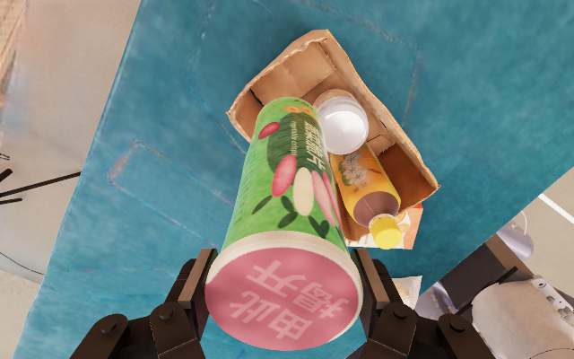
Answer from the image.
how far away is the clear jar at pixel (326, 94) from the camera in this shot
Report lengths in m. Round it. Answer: 0.44
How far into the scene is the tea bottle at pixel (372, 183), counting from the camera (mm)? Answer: 374
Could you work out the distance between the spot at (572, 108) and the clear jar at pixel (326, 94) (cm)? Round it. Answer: 38
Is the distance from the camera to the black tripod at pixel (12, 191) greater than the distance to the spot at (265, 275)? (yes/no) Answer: yes
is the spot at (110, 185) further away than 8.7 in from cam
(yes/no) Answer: yes
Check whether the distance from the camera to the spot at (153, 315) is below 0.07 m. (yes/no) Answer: no
